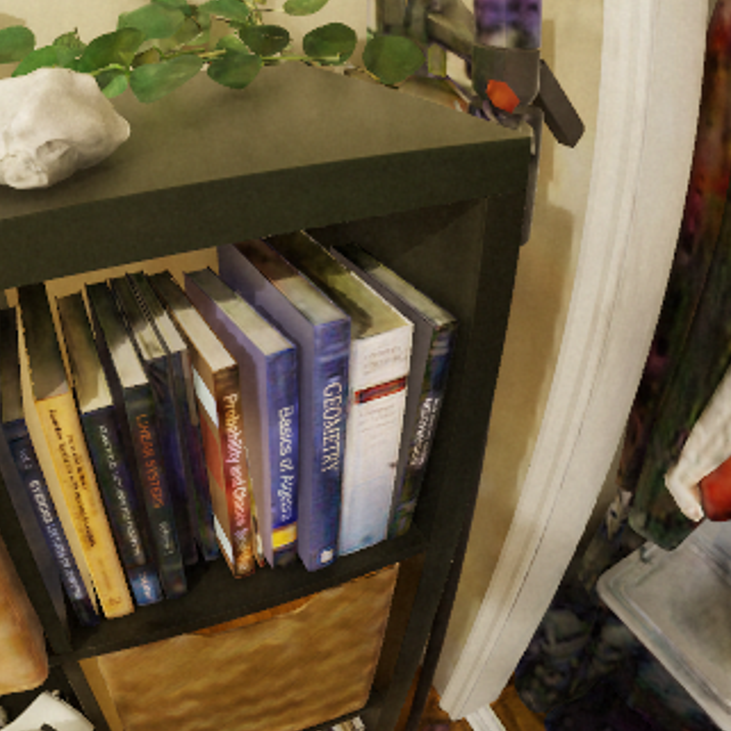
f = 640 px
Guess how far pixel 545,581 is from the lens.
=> 120.0cm
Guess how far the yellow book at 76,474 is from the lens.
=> 40.0cm
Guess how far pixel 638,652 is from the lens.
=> 135.3cm
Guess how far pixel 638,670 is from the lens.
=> 136.5cm
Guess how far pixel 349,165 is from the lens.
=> 34.9cm
